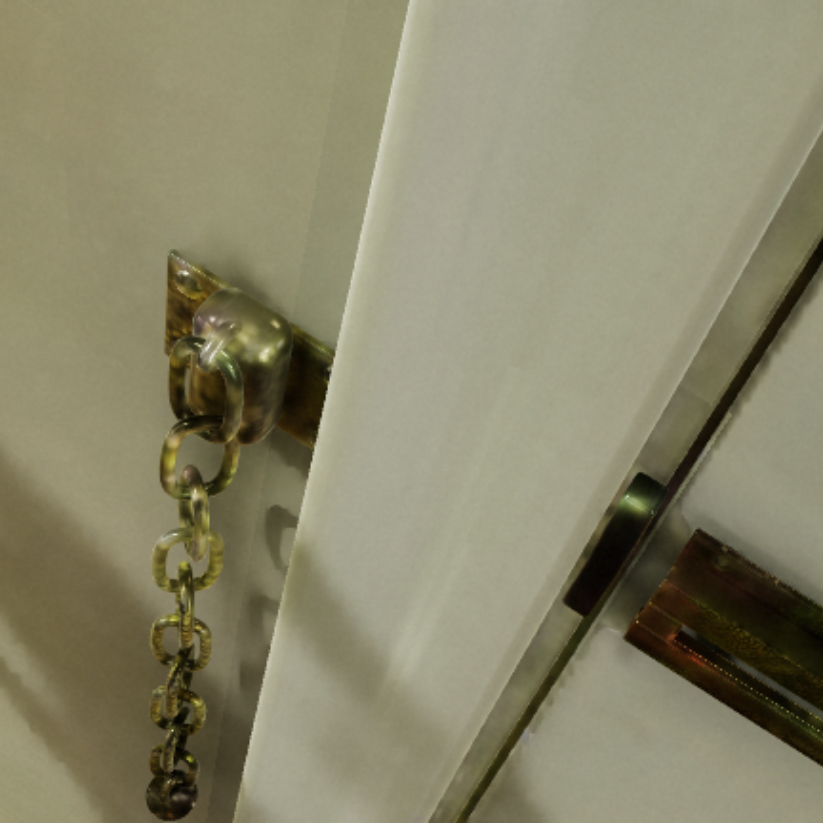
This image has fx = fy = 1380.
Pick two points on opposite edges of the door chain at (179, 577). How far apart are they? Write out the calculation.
Real size ≈ 1.2 cm
Endpoints: (152, 575), (215, 581)
Size in pixels = √((215 - 152)² + (581 - 575)²) = 63 px
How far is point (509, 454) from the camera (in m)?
0.194
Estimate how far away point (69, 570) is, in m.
0.337
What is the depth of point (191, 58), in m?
0.188
